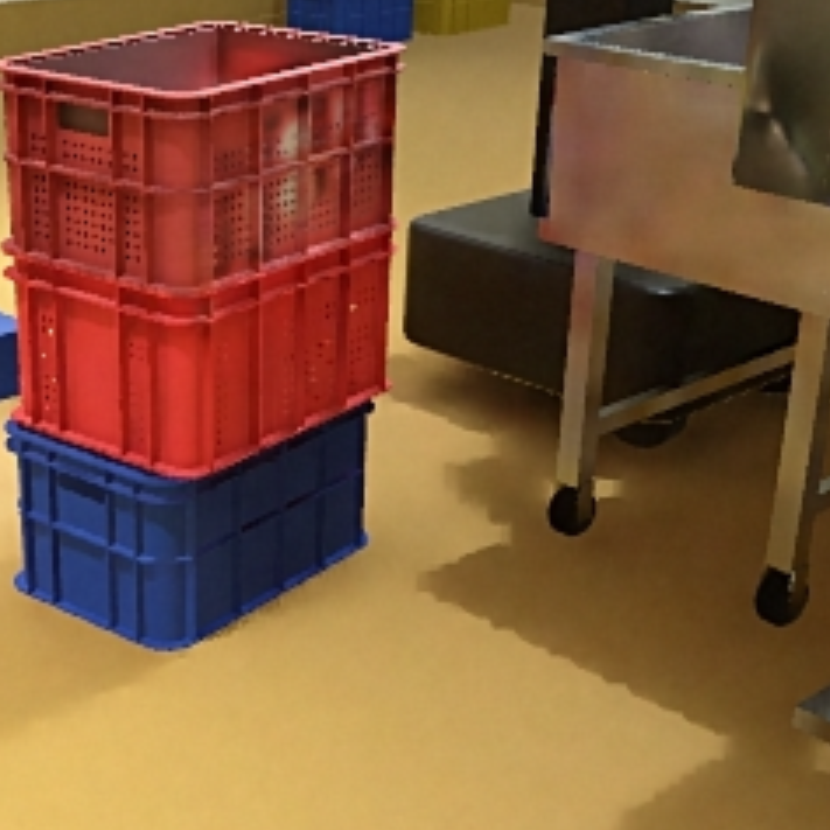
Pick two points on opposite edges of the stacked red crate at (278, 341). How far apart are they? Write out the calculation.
Physical size ≈ 54.6 cm
Edges: (17, 369), (387, 343)
Apparent size = √((387 - 17)² + (369 - 343)²) = 371 px
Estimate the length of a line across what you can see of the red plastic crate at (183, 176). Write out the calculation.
Physical size ≈ 54.6 cm
Edges: (3, 157), (394, 157)
Apparent size = 394 - 3 = 391 px
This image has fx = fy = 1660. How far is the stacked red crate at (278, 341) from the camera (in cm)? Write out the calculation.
Depth = focal length × physical size / apparent size = 1660 × 54.6 / 371 = 244.3 cm
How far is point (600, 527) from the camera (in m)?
2.618
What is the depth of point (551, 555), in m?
2.529
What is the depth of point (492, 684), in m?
2.183
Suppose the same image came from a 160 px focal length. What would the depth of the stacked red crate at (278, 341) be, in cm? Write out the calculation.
Depth = focal length × physical size / apparent size = 160 × 54.6 / 371 = 23.5 cm
